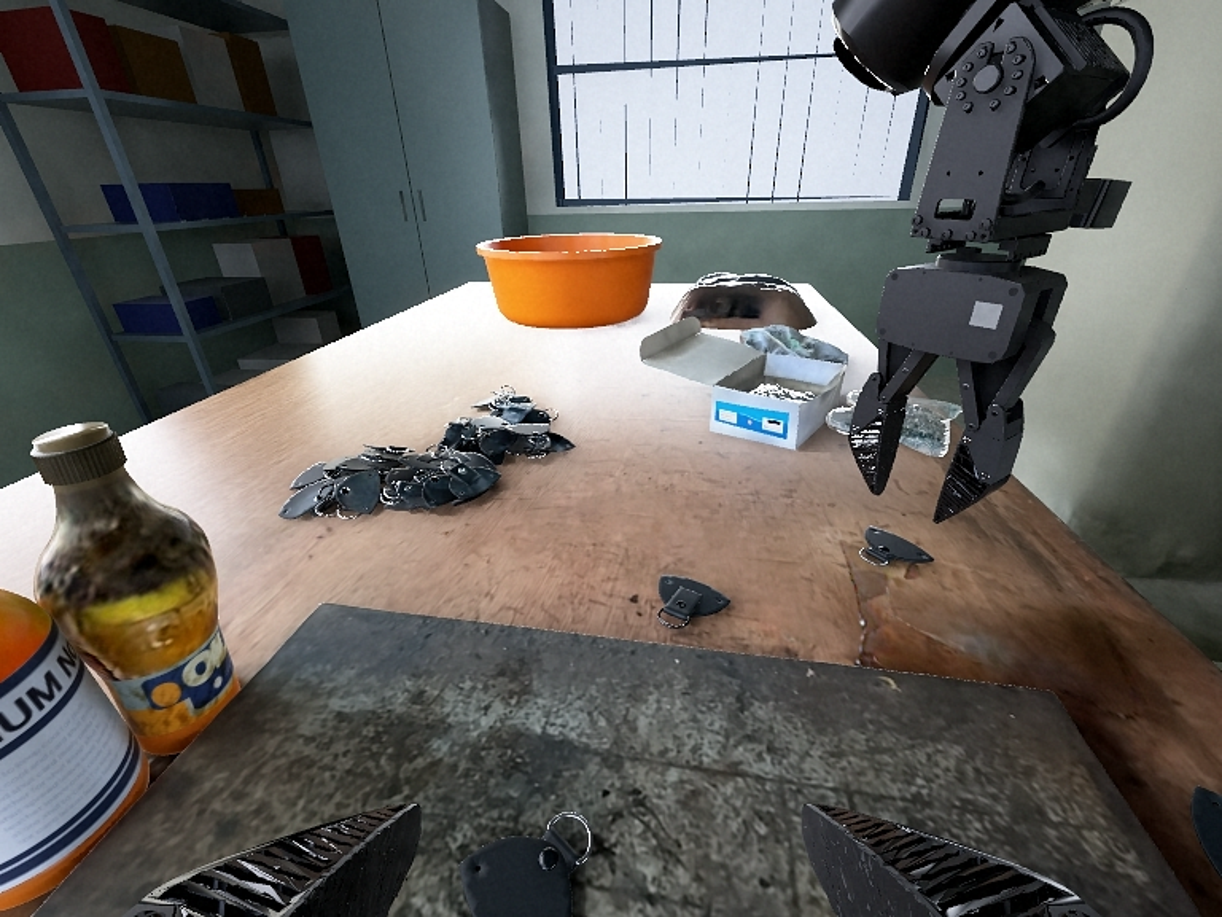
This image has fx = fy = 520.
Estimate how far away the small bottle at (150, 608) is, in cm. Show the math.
Physical span ≈ 13.5 cm
Opposite edges: (60, 485), (222, 707)
Span in pixels = √((222 - 60)² + (707 - 485)²) = 275 px
Depth = focal length · physical span / span in pixels = 520 · 13.5 / 275 = 25.5 cm
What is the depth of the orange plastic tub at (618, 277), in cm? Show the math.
Physical span ≈ 32.8 cm
Opposite edges: (490, 281), (650, 281)
Span in pixels = 650 - 490 = 160 px
Depth = focal length · physical span / span in pixels = 520 · 32.8 / 160 = 106.6 cm
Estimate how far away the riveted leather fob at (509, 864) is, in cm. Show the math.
Physical span ≈ 5.0 cm
Opposite edges: (460, 864), (583, 864)
Span in pixels = 583 - 460 = 123 px
Depth = focal length · physical span / span in pixels = 520 · 5.0 / 123 = 21.1 cm
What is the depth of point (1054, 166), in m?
0.31
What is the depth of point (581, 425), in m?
0.63
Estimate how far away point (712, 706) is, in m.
0.27
